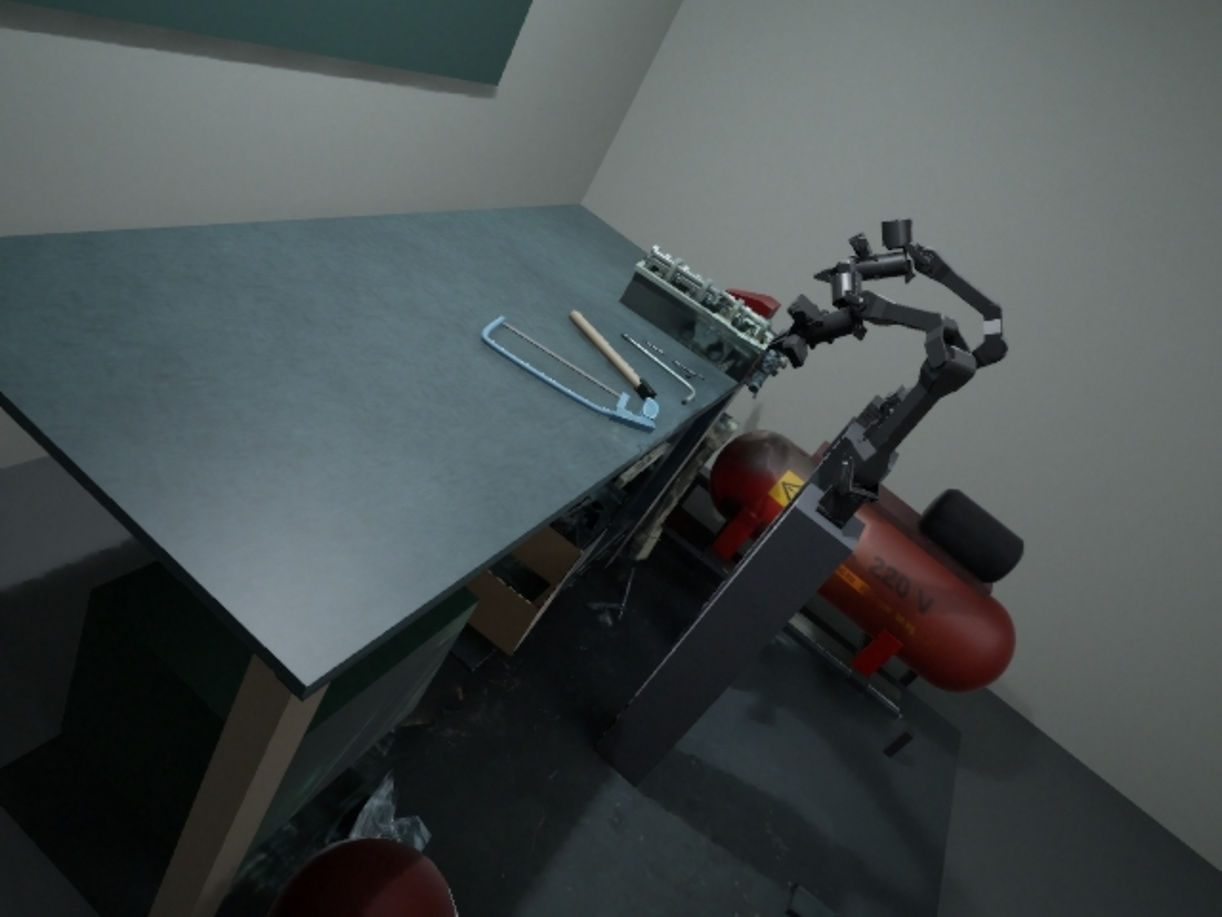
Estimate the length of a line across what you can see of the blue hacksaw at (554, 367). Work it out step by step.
Real span ≈ 36.1 cm
Opposite edges: (484, 328), (654, 423)
Span in the image = √((654 − 484)² + (423 − 328)²) = 195 px
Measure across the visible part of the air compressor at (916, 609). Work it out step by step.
Real span ≈ 51.8 cm
Opposite edges: (911, 670), (927, 508)
Span in the image = √((927 − 911)² + (670 − 508)²) = 163 px
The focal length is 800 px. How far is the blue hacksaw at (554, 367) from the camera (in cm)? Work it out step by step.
Distance = focal length × real span / span in the image = 800 × 36.1 / 195 = 148.1 cm
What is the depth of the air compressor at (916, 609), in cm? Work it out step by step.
Distance = focal length × real span / span in the image = 800 × 51.8 / 163 = 254.2 cm
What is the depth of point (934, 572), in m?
2.466
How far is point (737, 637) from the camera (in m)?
1.711
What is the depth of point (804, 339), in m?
1.724
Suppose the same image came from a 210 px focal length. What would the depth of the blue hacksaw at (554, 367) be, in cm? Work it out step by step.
Distance = focal length × real span / span in the image = 210 × 36.1 / 195 = 38.9 cm
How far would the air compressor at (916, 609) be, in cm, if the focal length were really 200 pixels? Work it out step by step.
Distance = focal length × real span / span in the image = 200 × 51.8 / 163 = 63.6 cm
